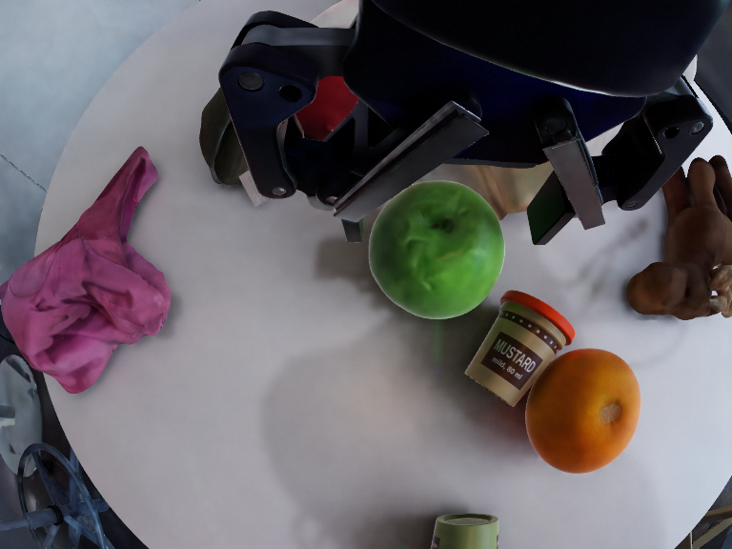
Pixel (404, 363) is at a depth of 20.7 cm.
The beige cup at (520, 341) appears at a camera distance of 16.5 cm.
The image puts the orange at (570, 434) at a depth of 13.8 cm.
